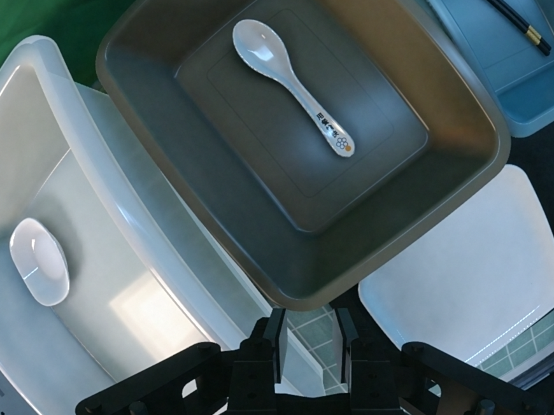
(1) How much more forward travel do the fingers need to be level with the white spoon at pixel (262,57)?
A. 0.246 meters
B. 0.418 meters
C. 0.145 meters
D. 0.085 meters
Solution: C. 0.145 meters
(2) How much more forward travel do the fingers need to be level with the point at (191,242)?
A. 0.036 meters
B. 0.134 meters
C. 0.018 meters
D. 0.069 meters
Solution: B. 0.134 meters
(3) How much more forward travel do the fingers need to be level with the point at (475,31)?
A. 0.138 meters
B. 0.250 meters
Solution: A. 0.138 meters
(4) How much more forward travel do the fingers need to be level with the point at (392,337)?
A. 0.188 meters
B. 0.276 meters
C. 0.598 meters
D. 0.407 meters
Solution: A. 0.188 meters
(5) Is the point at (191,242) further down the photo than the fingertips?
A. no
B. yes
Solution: A. no
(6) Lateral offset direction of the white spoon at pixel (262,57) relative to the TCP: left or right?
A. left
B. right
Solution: A. left
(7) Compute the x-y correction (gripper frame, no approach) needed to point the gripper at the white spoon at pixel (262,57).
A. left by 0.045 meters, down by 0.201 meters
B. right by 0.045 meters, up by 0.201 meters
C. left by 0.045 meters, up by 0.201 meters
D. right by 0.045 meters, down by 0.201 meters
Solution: C. left by 0.045 meters, up by 0.201 meters
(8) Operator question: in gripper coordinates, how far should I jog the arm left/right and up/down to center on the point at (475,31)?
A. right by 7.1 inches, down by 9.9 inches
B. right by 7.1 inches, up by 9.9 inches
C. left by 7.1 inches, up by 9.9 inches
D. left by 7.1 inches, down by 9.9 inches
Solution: B. right by 7.1 inches, up by 9.9 inches
